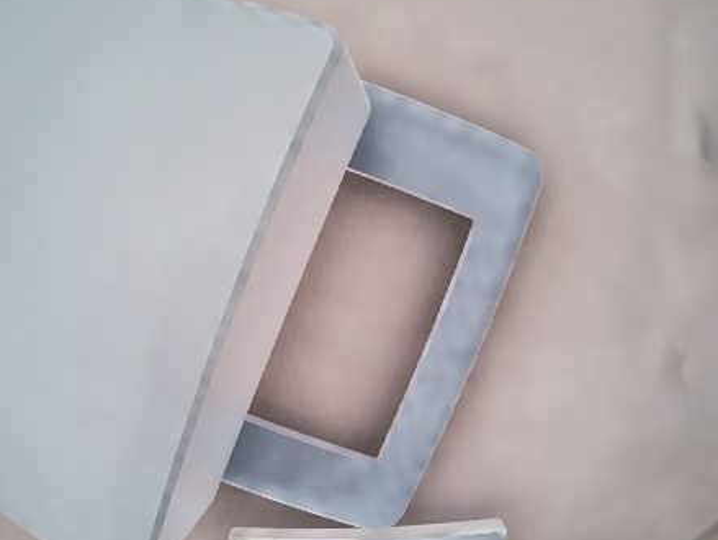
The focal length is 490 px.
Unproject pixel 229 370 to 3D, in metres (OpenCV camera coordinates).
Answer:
(-0.017, 0.013, 0.061)

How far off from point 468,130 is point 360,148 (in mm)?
21

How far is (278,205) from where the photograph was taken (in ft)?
0.169

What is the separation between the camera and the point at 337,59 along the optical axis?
49mm

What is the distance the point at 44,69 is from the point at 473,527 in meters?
0.117

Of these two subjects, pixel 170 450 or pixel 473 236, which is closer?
pixel 170 450

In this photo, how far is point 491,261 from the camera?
0.291 feet

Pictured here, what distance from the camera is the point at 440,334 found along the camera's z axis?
89 millimetres

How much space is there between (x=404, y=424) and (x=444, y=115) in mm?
59

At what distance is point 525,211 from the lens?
90 millimetres

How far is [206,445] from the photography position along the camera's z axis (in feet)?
0.212

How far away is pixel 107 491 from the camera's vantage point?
0.182ft

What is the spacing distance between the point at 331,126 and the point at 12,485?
0.071m

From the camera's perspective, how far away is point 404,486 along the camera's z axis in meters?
0.092

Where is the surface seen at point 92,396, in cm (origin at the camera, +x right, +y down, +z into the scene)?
(-3.4, 1.6, 5.4)

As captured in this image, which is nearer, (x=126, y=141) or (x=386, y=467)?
(x=126, y=141)
